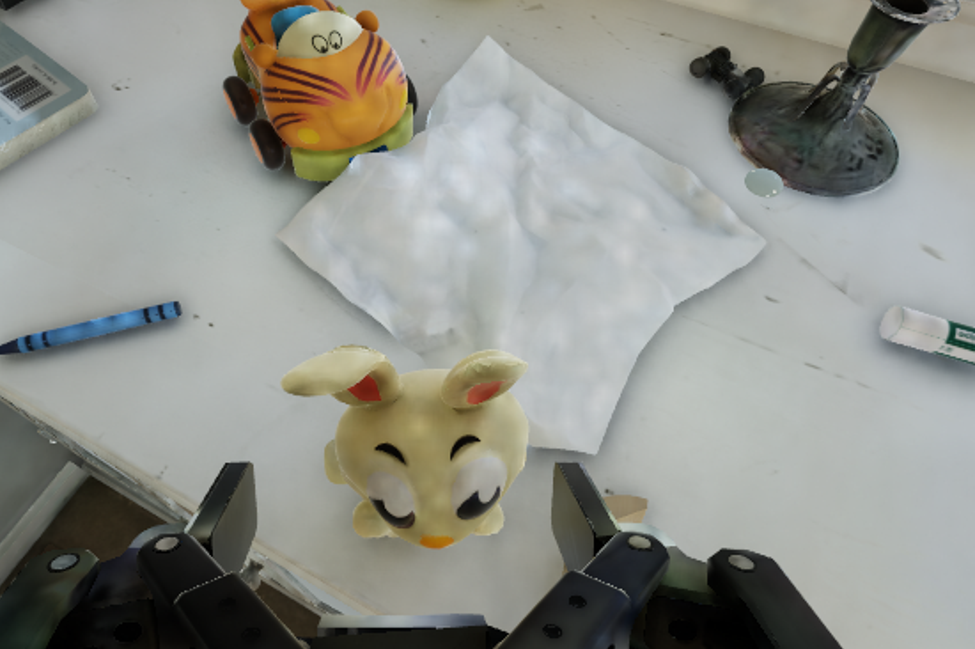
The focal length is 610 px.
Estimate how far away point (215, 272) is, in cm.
31.5
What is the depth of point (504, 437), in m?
0.173
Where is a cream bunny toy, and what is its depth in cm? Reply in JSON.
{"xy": [387, 447], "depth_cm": 16.7}
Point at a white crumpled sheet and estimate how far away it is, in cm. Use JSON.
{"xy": [435, 222], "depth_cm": 31.0}
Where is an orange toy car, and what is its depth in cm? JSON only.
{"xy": [305, 46], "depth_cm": 31.1}
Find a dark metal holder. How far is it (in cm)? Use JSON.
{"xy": [814, 137], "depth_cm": 34.0}
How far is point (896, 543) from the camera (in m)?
0.242
